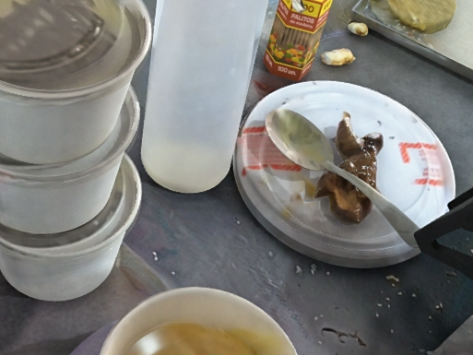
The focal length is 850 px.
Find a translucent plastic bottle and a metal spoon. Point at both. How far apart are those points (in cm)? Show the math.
Translucent plastic bottle: at (206, 45), depth ≈ 50.5 cm
Metal spoon: at (288, 128), depth ≈ 63.9 cm
Gap across the image ≈ 7.3 cm
Depth gap = 63.9 - 50.5 = 13.4 cm
Straight-line distance = √(gap across the image² + depth gap²) = √(7.3² + 13.4²) = 15.3 cm
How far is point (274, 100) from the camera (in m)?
0.673
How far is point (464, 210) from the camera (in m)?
0.482
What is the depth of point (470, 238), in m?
0.625
